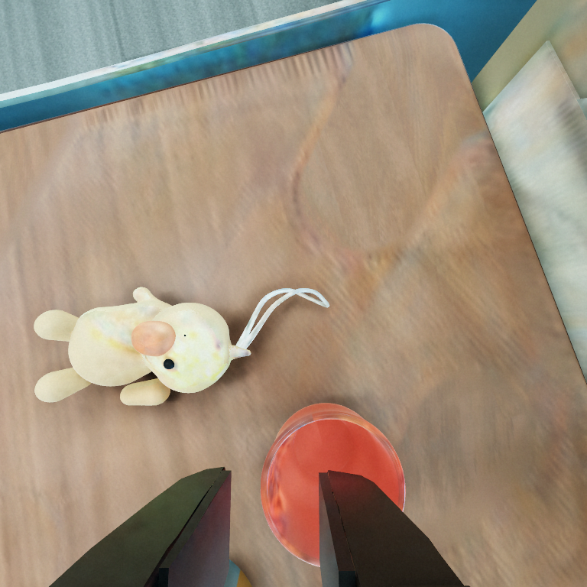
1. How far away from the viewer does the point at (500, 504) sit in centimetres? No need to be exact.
~11 centimetres
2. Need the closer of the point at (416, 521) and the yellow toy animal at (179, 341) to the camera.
the yellow toy animal at (179, 341)
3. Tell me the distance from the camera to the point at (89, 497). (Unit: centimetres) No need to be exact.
~11 centimetres
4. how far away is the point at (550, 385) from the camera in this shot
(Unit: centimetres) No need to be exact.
~12 centimetres
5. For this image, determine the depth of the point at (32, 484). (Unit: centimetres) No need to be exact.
~11 centimetres
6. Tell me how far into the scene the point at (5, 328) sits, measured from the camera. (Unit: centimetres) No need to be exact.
~12 centimetres
